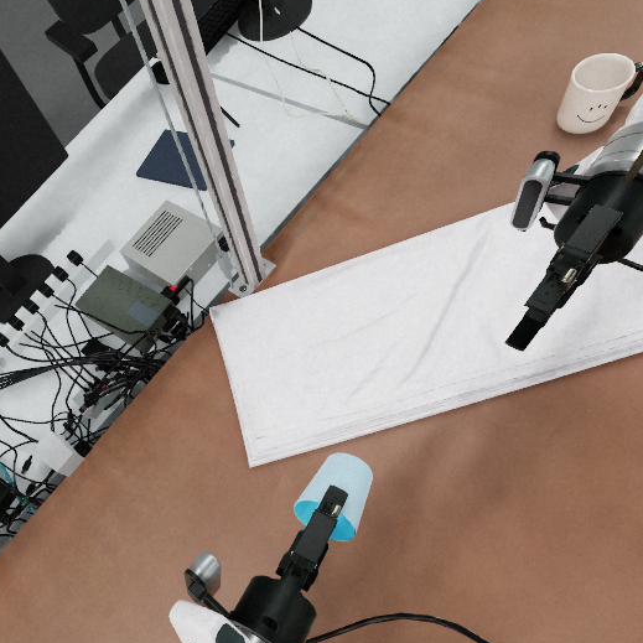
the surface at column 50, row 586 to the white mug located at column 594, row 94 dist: 129 cm
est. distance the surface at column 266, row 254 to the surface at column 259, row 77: 56 cm
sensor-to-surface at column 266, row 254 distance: 101 cm
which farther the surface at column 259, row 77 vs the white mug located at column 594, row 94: the surface at column 259, row 77
